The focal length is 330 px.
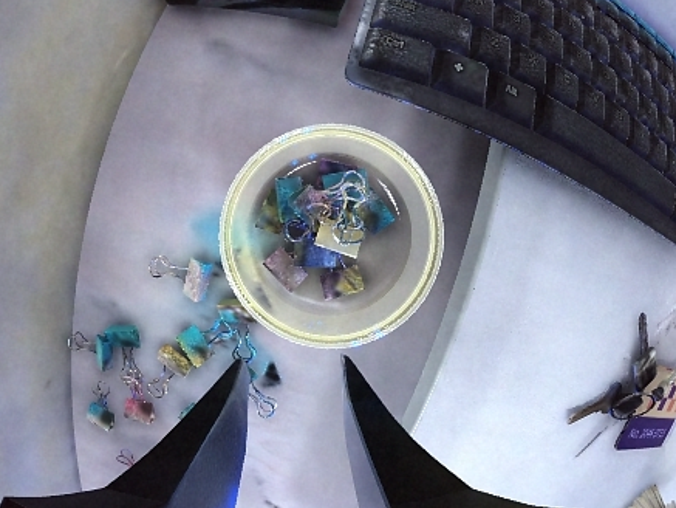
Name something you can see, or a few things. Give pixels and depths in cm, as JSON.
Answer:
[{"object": "binder clip", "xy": [286, 212], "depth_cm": 16.8}]

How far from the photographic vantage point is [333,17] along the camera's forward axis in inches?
6.35

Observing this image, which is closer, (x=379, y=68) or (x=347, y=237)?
(x=379, y=68)

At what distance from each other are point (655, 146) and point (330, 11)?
0.20m

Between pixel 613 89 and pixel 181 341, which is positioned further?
pixel 181 341

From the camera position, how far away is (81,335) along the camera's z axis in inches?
7.13

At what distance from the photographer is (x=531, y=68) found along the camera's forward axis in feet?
0.35

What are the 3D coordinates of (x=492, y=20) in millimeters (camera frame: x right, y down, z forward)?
(69, -101, 106)

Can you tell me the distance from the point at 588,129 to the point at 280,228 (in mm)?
166

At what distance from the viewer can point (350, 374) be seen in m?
0.09

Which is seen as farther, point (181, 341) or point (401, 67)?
point (181, 341)

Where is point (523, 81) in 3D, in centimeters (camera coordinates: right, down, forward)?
(7.9, -7.2, 10.9)

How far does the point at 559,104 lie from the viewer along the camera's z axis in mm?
107

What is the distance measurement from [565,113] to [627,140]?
0.160 ft

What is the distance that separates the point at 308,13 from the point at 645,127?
0.667ft

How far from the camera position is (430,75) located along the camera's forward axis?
0.11 metres

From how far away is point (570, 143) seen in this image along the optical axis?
4.35 inches

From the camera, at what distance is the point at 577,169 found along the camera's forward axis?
0.11 metres
